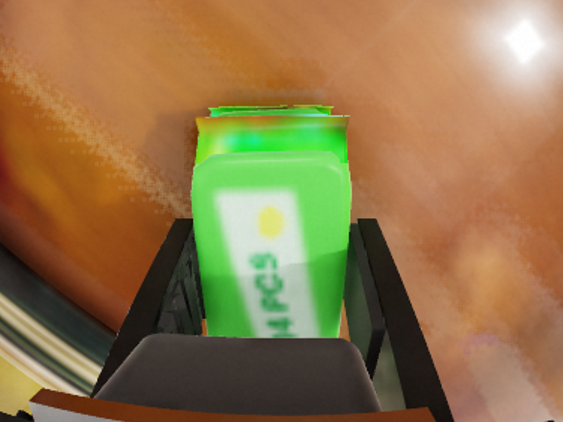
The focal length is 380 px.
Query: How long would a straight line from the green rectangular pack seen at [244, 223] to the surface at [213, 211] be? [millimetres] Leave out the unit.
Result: 9
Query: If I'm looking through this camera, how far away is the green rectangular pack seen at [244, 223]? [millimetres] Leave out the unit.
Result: 105
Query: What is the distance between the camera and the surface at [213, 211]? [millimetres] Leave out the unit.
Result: 103
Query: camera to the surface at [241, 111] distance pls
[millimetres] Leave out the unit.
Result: 130
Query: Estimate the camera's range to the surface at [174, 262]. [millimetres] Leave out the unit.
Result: 100
